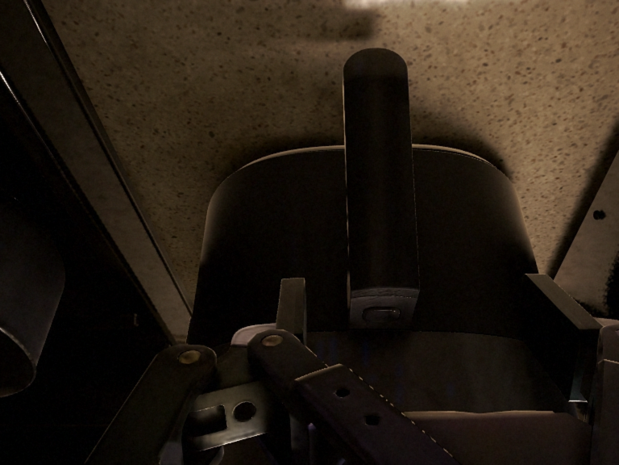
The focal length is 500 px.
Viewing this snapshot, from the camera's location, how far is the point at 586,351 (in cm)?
12.4

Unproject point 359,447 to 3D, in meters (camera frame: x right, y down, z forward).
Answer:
(0.008, 0.034, 0.077)

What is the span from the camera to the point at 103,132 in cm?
36.8

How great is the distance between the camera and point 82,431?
1.470 ft

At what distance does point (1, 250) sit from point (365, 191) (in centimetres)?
22.6

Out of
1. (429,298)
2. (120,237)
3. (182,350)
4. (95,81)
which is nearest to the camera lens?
(182,350)

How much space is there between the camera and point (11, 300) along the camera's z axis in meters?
0.304

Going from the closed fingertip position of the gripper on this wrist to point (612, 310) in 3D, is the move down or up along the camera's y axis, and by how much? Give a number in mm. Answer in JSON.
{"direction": "down", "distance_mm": 36}

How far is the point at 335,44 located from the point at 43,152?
0.626 ft

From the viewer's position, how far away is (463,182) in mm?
339

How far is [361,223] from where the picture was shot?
0.251m

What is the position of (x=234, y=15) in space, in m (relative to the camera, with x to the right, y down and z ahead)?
(-0.045, -0.130, 0.299)

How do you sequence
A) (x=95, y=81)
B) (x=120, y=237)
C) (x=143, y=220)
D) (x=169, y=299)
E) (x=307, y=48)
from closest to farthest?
(x=307, y=48) → (x=95, y=81) → (x=120, y=237) → (x=143, y=220) → (x=169, y=299)

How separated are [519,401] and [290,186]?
0.188m

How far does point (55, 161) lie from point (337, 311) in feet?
0.643

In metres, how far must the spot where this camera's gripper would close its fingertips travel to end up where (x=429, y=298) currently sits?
0.119

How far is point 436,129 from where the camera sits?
0.364 meters

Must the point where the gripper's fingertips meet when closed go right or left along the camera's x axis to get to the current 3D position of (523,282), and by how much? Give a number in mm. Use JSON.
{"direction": "right", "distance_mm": 34}

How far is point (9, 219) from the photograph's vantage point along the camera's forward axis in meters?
0.317

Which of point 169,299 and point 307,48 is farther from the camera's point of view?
point 169,299

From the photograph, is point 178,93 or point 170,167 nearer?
point 178,93

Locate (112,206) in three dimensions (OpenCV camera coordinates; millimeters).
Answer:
(-148, -20, 374)

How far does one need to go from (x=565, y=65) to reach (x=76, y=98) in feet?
1.051

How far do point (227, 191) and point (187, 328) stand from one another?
22.8 centimetres

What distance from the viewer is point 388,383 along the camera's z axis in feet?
0.831

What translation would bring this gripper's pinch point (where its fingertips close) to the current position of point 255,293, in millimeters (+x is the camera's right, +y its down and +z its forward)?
(-65, 15, 126)

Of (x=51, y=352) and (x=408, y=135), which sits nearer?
(x=408, y=135)
